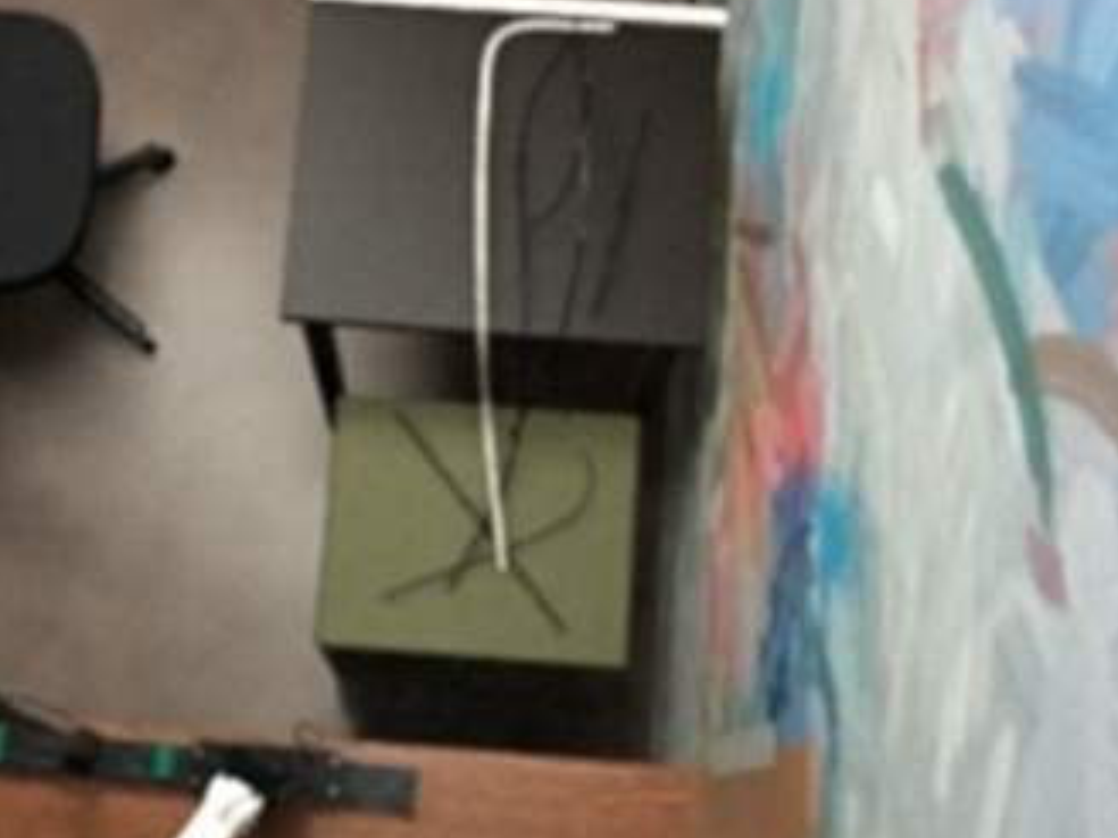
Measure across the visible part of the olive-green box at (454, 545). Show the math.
Physical span ≈ 47.7 cm
Edges: (324, 535), (633, 559)
Apparent span = √((633 - 324)² + (559 - 535)²) = 310 px
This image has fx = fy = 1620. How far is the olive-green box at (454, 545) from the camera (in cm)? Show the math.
Depth = focal length · physical span / apparent span = 1620 · 47.7 / 310 = 249.3 cm
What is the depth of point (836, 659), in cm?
154.2
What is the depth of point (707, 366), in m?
2.56
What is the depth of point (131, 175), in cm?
305.2
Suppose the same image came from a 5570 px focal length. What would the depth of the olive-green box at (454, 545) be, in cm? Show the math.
Depth = focal length · physical span / apparent span = 5570 · 47.7 / 310 = 857.1 cm
